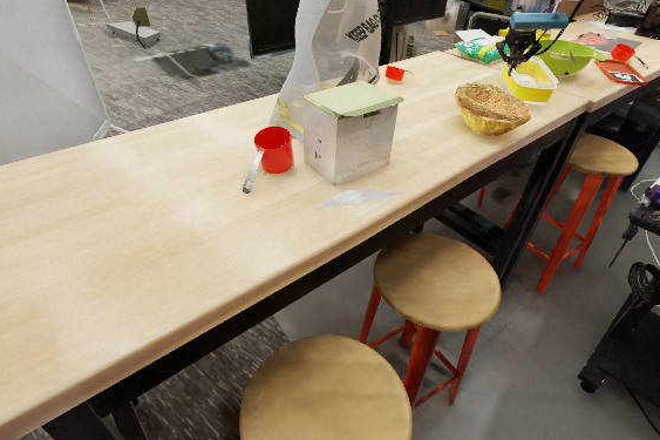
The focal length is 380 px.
> Would you say the white box at pixel (349, 144) is wider than 92 millimetres? (yes/no)
Yes.
> Estimate the distance from the camera to the stool at pixel (299, 399).
About 776 millimetres.
> Judging from the image, how far is the white box at pixel (349, 144) from the wicker basket at pixel (474, 120)?
About 393 millimetres, straight-line.
